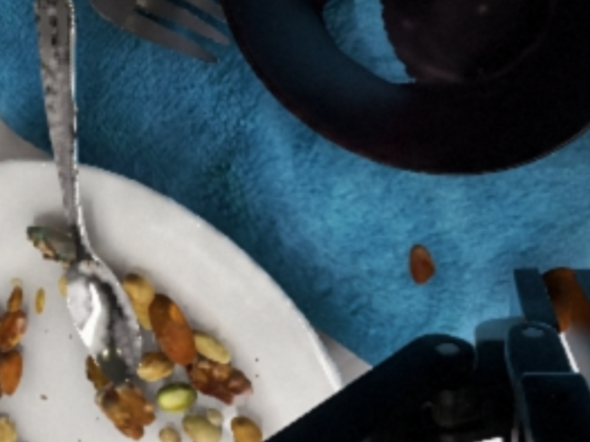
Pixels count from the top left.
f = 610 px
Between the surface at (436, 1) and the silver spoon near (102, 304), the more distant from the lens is the silver spoon near (102, 304).
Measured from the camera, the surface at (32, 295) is 8.6 inches away.
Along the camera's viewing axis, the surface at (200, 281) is 7.3 inches out.
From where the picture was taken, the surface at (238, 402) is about 7.9 inches away.
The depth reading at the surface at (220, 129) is 7.2 inches.
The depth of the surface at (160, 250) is 7.3 inches.
